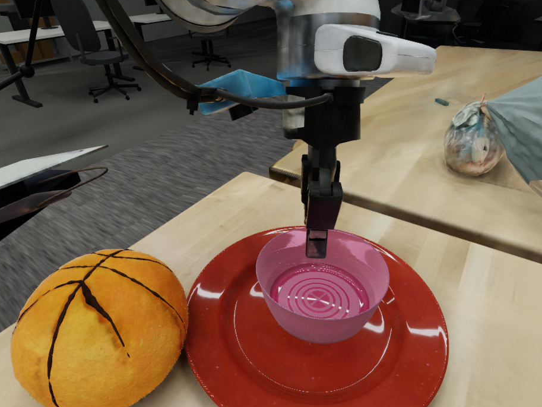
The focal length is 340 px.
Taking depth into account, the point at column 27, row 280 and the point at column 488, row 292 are 200.3 cm apart.
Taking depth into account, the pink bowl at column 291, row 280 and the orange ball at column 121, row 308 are 16.6 cm apart.
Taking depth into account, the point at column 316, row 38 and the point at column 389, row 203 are 35.1 cm apart.
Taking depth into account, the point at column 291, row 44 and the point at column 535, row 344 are 36.6 cm apart.
